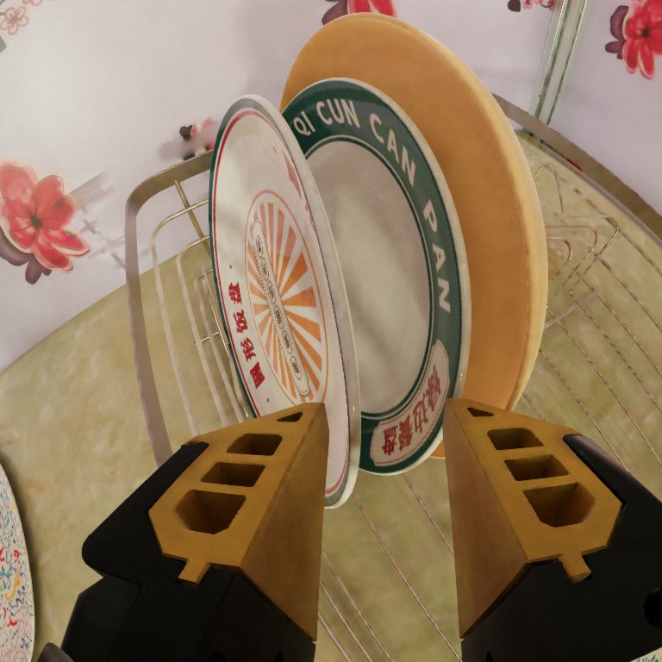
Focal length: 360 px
> Closer to the TCP: the spot at x=400, y=355 or the spot at x=643, y=340?
The spot at x=400, y=355
> Check whether the spot at x=369, y=338 sits less than 10 centimeters away from the jaw tips. Write 1 for yes and 0 for no.
1
